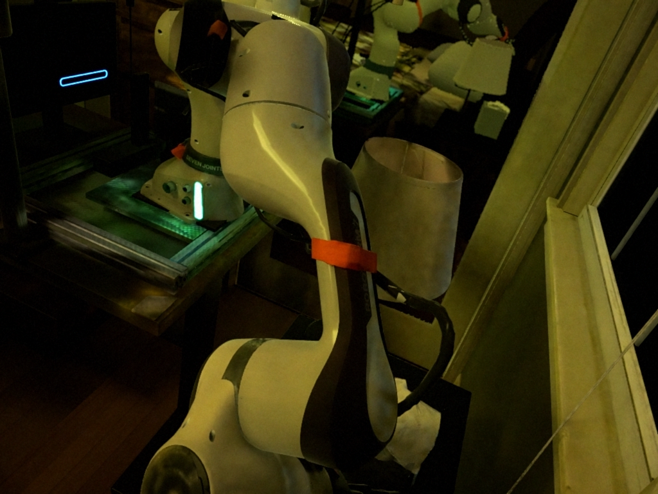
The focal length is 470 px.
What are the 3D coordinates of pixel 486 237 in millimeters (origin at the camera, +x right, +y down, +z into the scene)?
(501, -30, 1502)

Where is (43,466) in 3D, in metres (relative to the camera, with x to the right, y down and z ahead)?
(-0.753, 0.579, 1.247)

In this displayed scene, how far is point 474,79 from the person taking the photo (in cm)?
130.5

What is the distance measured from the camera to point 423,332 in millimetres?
1765

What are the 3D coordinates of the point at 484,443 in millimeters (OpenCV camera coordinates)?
(360, 454, 1092)

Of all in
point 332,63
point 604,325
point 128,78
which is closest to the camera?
point 332,63

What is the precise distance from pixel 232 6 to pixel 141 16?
1233 millimetres

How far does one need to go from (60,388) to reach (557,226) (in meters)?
1.484

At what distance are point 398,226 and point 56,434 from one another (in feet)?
4.031

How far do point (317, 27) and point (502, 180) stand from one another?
0.967 m

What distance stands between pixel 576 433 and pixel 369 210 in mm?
398

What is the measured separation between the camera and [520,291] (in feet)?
4.452

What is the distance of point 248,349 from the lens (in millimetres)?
411

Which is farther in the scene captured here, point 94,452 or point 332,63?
point 94,452

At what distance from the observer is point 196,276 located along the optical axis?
3.022 feet

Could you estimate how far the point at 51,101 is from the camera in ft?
3.675

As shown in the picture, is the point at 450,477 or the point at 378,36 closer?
the point at 450,477

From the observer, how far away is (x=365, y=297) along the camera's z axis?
1.272 ft

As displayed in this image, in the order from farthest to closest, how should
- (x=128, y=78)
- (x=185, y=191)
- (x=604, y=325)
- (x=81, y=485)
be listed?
1. (x=128, y=78)
2. (x=81, y=485)
3. (x=185, y=191)
4. (x=604, y=325)

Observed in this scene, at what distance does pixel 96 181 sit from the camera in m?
1.105

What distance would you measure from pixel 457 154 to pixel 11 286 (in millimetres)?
1229

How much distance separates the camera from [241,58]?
45.8cm

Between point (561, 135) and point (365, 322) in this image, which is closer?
point (365, 322)
